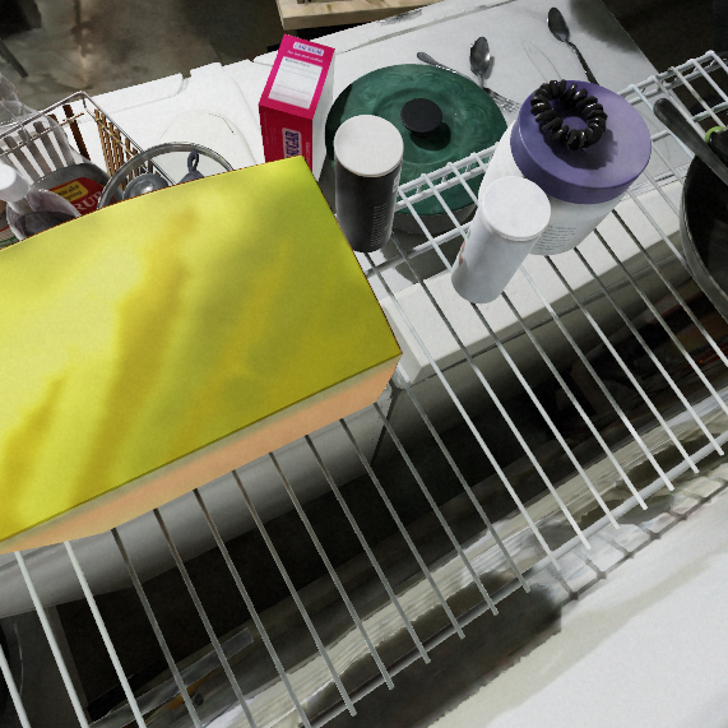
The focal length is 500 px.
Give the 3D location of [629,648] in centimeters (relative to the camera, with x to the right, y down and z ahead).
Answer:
(13.0, 13.8, 22.8)

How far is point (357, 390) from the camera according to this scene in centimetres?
25.5

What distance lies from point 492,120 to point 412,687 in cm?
64.6

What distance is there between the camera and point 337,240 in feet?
0.750

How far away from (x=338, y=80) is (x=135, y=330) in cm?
76.0

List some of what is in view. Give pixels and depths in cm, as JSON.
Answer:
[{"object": "coiled hair tie", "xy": [592, 117], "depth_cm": 30.6}, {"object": "small white bottle", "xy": [491, 263], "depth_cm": 31.2}, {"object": "small black container", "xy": [369, 208], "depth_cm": 32.0}]

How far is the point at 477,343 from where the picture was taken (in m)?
0.620

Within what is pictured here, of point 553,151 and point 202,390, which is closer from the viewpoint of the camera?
point 202,390

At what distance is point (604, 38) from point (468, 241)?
83.5cm

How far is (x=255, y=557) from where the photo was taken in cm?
144.8

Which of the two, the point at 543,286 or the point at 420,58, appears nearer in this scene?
the point at 543,286

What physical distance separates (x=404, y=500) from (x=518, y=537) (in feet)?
3.011

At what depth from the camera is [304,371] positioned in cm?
21.4

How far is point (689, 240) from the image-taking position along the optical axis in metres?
0.351

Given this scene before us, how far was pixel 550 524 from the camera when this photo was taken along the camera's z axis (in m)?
0.571

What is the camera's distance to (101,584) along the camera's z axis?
3.460 feet

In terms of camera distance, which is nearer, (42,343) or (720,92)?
(42,343)

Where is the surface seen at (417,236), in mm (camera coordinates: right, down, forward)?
(85, -185, 742)
